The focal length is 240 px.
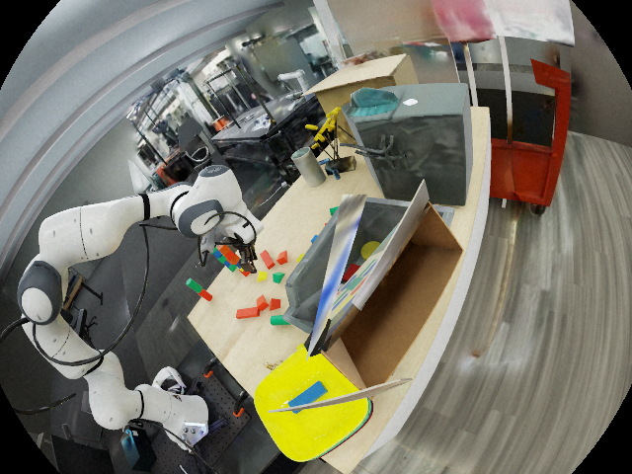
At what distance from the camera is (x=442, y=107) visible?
1.501 ft

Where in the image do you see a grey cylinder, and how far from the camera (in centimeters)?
(307, 167), 95.8 centimeters

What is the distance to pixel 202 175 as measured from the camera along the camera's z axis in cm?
47.7

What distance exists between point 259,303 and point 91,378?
1.836ft

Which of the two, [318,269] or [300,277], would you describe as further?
[318,269]

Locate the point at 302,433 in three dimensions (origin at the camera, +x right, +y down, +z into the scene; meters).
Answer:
(-0.027, 0.399, 0.375)

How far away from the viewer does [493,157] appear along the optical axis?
1199mm

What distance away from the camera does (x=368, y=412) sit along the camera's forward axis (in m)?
0.320

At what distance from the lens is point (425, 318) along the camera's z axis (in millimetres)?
260

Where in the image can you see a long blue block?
[305,396]

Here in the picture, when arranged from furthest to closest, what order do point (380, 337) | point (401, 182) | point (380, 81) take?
point (380, 81), point (401, 182), point (380, 337)

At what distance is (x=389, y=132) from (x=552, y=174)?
136.5 centimetres

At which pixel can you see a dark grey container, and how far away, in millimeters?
[423,139], 523 millimeters

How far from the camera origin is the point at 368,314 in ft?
1.397

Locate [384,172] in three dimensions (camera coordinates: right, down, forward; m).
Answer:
(0.204, -0.193, 0.678)

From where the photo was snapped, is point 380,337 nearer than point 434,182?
Yes

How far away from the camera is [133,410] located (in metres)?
0.367

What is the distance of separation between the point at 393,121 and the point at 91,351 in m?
0.938

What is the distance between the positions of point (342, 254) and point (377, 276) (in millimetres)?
53

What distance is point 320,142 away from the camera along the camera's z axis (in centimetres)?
194.9
